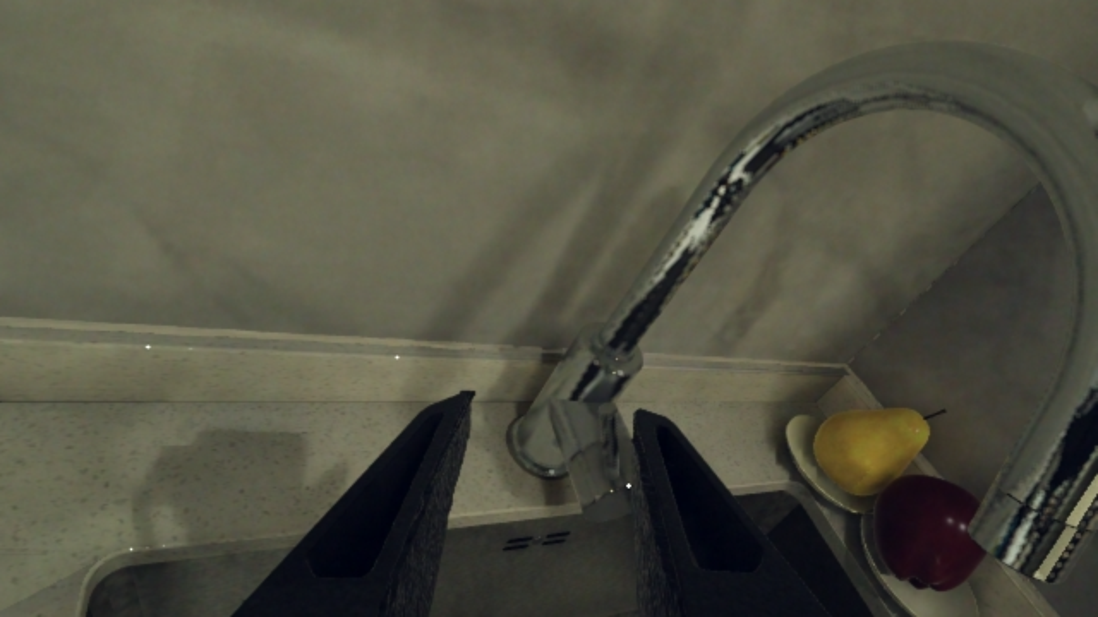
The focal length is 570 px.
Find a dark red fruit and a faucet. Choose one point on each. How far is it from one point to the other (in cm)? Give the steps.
Dark red fruit: pixel (908, 528), depth ≈ 43.8 cm
Faucet: pixel (603, 499), depth ≈ 31.9 cm
Difference in the image plane ≈ 25.2 cm
Depth difference = 43.8 - 31.9 = 11.9 cm
Distance = √(difference in the image plane² + depth difference²) = √(25.2² + 11.9²) = 27.9 cm
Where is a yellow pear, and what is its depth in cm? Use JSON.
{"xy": [874, 437], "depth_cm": 48.7}
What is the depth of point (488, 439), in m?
0.397
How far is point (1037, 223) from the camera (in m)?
0.470
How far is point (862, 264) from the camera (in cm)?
47.4
